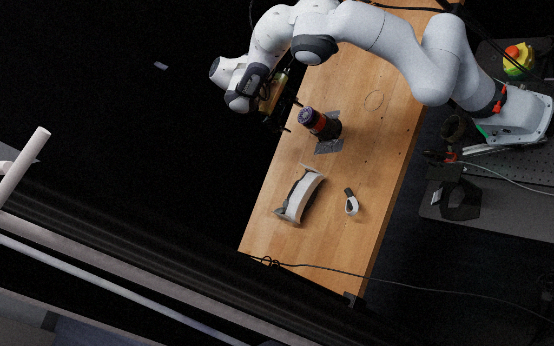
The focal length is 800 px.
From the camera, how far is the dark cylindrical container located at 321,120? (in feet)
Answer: The depth is 9 ft.
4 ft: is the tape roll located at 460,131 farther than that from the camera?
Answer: yep
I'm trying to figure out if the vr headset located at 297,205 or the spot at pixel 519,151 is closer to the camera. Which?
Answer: The spot at pixel 519,151, it seems.
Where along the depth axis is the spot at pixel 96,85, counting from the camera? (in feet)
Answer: Roughly 9 ft from the viewpoint.
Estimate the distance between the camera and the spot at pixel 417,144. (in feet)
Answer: It's about 12 ft away.
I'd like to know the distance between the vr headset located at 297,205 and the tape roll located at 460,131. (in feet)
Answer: ~2 ft
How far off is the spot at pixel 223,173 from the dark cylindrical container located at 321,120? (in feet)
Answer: roughly 2 ft
